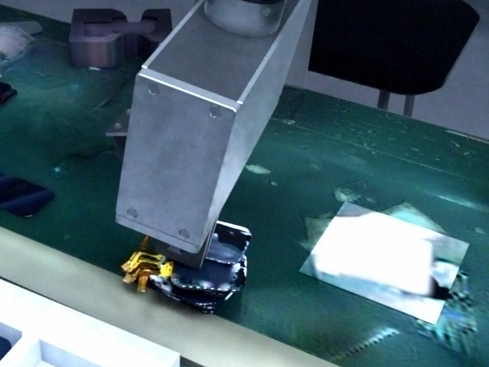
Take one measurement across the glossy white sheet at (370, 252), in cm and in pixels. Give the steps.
Physical size: about 9.6 cm
Opposite edges: (323, 234), (452, 284)
Size in pixels = sqrt((452 - 323)^2 + (284 - 234)^2) = 138 px
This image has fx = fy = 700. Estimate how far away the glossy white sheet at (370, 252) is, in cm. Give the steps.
Distance = focal length * physical size / size in pixels = 700 * 9.6 / 138 = 48.7 cm
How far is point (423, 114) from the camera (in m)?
2.060
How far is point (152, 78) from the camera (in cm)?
28.1
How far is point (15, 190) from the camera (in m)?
0.549
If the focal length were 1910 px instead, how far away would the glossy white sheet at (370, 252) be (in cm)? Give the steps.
Distance = focal length * physical size / size in pixels = 1910 * 9.6 / 138 = 132.9 cm
